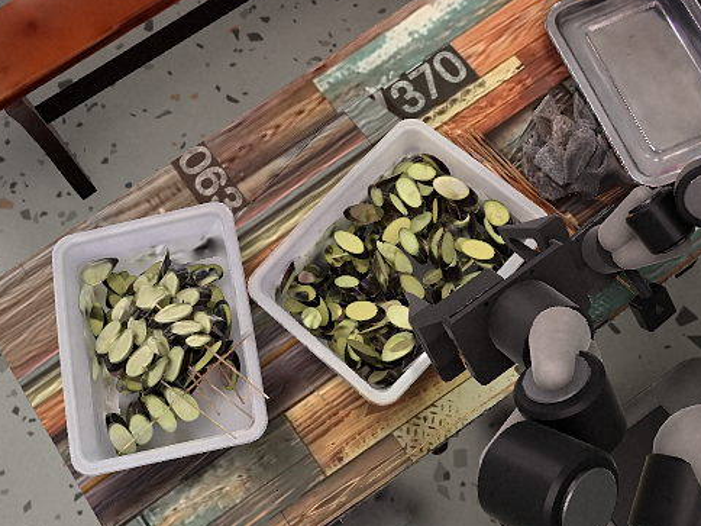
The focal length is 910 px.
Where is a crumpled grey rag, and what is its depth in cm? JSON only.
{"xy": [575, 163], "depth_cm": 116.4}
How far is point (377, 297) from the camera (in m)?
1.162
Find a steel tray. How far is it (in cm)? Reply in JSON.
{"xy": [653, 96], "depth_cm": 122.3}
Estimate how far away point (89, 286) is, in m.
1.229
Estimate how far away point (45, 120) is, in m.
1.978
